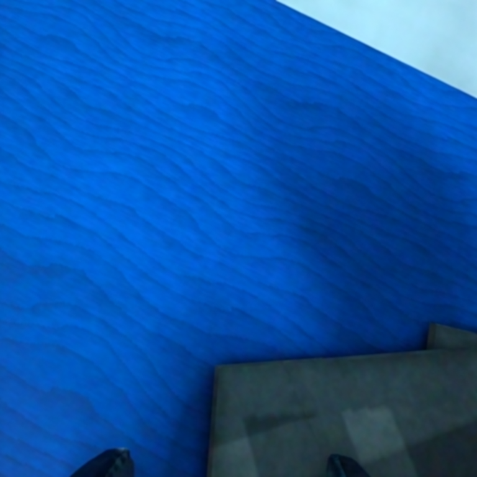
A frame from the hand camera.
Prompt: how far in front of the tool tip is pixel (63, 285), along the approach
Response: Approximately 4.8 centimeters.

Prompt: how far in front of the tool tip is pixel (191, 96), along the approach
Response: Approximately 10.3 centimeters.

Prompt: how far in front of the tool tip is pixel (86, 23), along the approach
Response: Approximately 11.8 centimeters.

